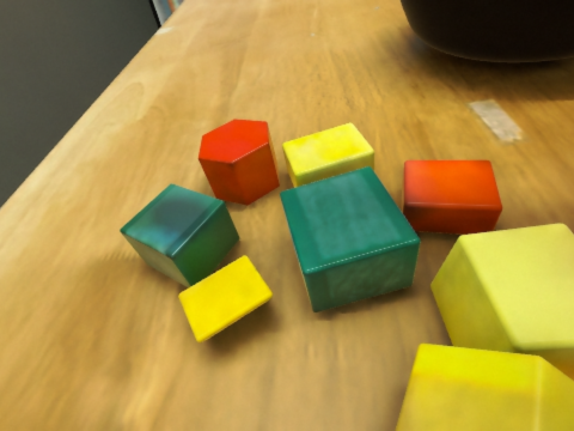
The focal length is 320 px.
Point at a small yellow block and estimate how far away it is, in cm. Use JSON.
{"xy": [243, 296], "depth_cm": 10.7}
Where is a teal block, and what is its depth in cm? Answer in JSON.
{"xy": [187, 232], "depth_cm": 12.5}
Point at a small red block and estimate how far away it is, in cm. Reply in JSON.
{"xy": [476, 205], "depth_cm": 11.6}
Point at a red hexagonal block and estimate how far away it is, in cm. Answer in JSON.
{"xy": [237, 153], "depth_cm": 14.9}
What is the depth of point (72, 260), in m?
0.166
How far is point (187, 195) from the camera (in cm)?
14.1
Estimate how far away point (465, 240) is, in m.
0.094
